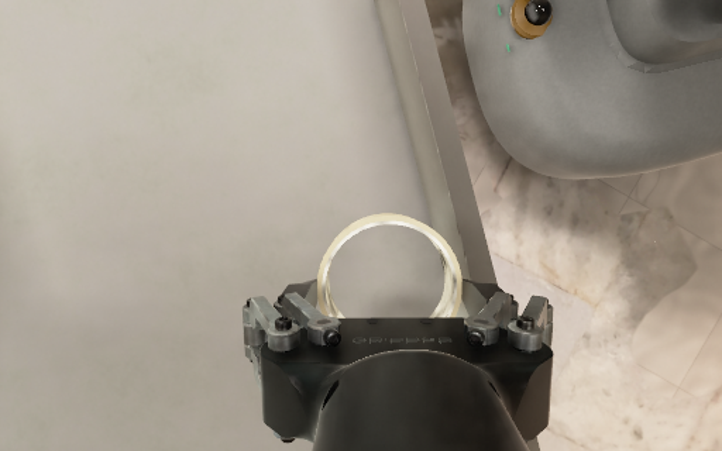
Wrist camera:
> Can you tell me whether the point at <360, 27> or the beige tape roll located at <454, 283> is closer to the camera?
The beige tape roll located at <454, 283>
> How far is the point at <74, 66> from where the picture was taken?
Approximately 13.7 in
> I want to know how far the point at <325, 117> is from the camera.
Approximately 13.9 in
> What's the camera-distance offset of the point at <41, 358> beyond the point at <303, 374>?
Approximately 9.7 in
> How far does the point at <41, 358> sit from the point at <532, 88>?
Approximately 28.4 in
> Find the depth of the point at <532, 88>.
Approximately 23.5 in
